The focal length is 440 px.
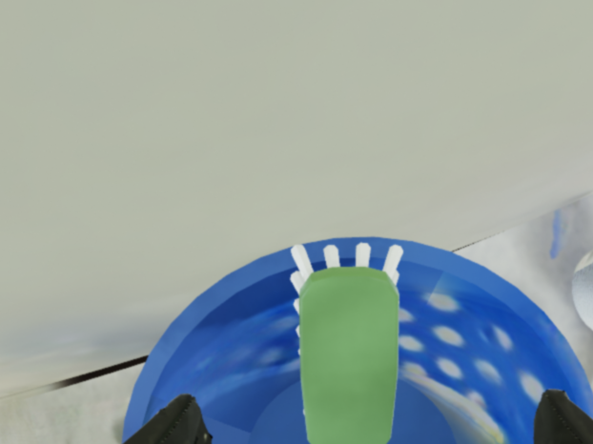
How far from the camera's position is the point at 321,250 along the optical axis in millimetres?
124

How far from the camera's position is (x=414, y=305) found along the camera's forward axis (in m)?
0.137

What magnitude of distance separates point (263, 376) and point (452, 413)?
3.14 inches

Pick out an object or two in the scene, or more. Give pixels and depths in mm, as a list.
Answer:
- green brush (352, 392): 112 mm

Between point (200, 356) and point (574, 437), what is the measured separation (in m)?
0.106

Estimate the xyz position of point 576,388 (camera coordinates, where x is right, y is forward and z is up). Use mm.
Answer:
(76, 99, -47)

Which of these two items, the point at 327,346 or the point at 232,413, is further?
the point at 232,413

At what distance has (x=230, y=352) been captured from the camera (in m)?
0.144

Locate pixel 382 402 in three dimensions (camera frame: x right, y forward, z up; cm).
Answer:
(2.3, 11.3, -5.0)

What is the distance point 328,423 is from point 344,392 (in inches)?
0.51

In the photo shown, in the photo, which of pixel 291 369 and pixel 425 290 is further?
pixel 291 369

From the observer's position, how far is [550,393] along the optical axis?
8.2cm

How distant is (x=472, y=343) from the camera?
0.135 m

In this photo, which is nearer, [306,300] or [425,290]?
[306,300]

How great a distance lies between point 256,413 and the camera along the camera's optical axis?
0.179 meters

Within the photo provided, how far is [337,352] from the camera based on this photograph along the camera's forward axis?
0.108m

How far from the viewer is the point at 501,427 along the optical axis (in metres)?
0.137

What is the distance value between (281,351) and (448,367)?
64mm
